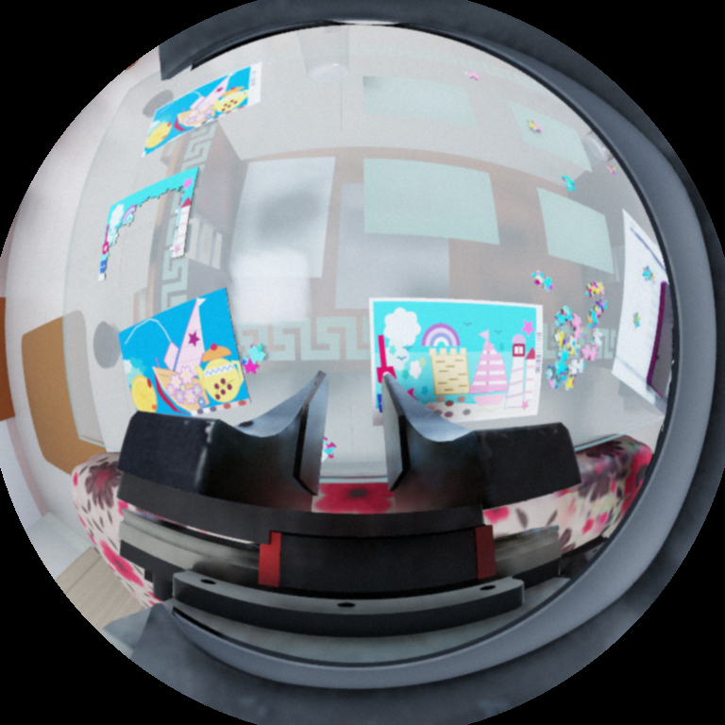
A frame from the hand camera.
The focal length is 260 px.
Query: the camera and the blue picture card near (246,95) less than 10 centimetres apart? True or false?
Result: false
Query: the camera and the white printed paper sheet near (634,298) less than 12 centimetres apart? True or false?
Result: false
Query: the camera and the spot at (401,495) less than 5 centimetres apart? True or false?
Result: false
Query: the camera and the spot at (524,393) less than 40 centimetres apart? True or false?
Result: true
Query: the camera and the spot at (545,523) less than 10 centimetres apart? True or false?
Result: false
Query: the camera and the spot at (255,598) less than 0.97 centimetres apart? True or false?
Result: false
